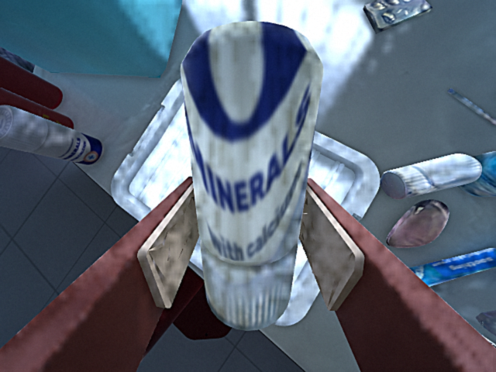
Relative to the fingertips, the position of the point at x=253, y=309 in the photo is lower.
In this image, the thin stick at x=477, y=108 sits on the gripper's right.
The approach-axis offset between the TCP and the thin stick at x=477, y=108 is 0.14 m.
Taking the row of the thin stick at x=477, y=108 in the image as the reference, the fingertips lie below it.
